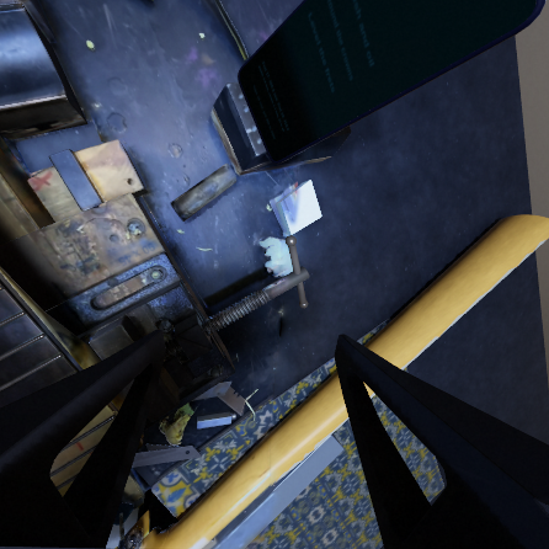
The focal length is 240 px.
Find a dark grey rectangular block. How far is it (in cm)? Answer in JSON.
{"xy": [197, 192], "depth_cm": 21.1}
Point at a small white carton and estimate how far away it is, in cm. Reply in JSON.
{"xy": [293, 211], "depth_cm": 26.1}
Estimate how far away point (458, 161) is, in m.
0.342
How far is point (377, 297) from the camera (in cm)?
33.9
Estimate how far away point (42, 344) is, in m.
0.140
